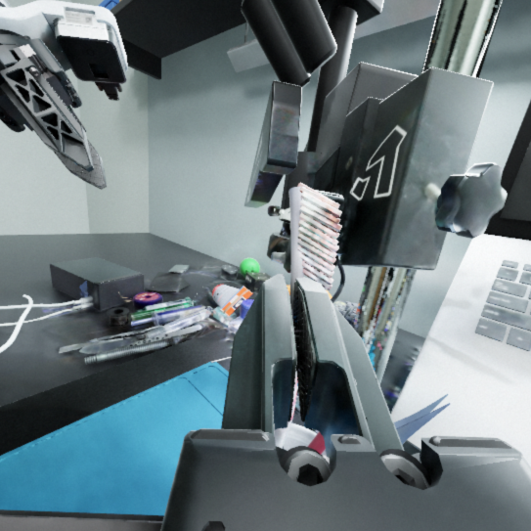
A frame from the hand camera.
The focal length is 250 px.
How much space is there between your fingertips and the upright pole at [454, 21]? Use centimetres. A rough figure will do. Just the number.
19
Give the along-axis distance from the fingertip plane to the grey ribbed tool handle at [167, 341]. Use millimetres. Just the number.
151
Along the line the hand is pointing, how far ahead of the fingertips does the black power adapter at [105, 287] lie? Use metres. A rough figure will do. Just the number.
0.25
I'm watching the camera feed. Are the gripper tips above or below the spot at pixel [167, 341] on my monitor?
Above
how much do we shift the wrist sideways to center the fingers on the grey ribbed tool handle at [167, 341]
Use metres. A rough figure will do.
0.14 to the left
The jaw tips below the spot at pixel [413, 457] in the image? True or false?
False
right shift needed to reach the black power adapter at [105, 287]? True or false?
False
